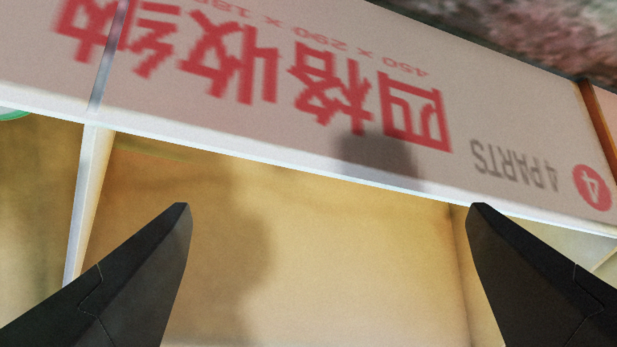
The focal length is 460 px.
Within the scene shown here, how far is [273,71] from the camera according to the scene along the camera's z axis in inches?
8.40

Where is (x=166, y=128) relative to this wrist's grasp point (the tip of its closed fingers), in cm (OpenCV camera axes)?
(-6.1, -2.9, 3.4)

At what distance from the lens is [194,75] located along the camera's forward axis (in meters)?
0.19

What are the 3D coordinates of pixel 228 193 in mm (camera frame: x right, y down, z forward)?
(-60, 15, 341)

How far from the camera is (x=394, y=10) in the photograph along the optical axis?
0.920 feet

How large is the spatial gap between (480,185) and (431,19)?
0.376ft

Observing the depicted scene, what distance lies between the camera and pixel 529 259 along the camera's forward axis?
10.9 centimetres

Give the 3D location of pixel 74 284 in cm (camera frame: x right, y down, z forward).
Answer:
(-5.1, 2.4, 9.9)

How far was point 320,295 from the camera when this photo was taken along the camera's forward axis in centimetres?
33.5

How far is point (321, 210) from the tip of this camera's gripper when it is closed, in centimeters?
22.8

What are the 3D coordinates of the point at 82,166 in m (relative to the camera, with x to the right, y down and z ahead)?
(-0.089, -0.003, 0.180)

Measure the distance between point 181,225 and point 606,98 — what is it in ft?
1.10

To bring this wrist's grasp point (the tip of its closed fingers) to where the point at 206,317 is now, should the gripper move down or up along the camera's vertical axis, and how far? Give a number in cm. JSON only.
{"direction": "down", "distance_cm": 8.2}

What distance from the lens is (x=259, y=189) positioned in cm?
35.4

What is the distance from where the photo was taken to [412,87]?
25.1 centimetres

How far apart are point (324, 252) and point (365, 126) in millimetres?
156

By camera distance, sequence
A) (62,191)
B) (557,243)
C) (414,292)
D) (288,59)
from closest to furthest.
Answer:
(288,59)
(62,191)
(557,243)
(414,292)

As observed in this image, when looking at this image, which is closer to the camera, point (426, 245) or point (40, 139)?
point (40, 139)

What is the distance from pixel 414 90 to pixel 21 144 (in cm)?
24.9

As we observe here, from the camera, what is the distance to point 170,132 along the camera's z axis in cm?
17.6

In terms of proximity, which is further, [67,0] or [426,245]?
[426,245]

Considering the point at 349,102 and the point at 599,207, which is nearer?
the point at 349,102

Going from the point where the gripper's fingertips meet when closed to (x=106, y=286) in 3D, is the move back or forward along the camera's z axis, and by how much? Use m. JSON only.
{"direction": "back", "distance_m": 0.043}

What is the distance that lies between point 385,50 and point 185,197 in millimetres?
172

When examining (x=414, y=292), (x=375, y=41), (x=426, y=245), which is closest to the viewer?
(x=375, y=41)

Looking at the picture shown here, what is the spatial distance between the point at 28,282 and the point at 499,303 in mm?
256

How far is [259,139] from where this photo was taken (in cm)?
19.2
